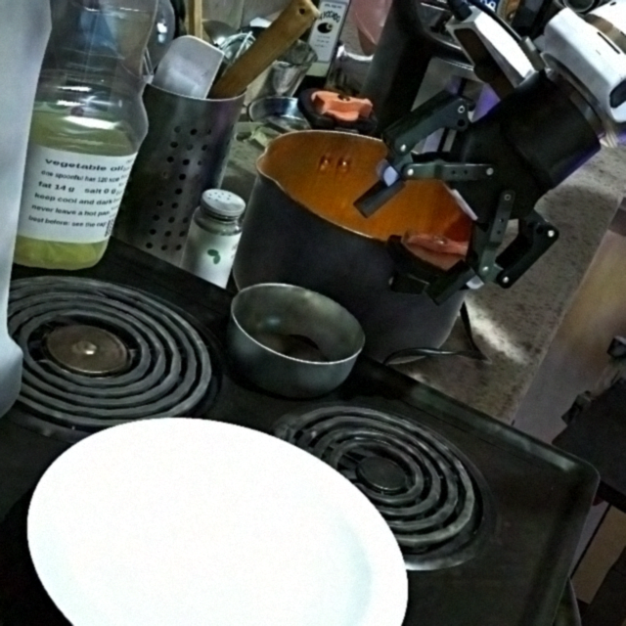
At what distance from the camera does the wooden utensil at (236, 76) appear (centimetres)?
105.7
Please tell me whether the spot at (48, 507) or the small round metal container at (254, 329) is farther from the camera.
small round metal container at (254, 329)
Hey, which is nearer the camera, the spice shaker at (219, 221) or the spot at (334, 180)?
spice shaker at (219, 221)
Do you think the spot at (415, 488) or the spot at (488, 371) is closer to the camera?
spot at (415, 488)
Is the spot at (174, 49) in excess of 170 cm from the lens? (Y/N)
N
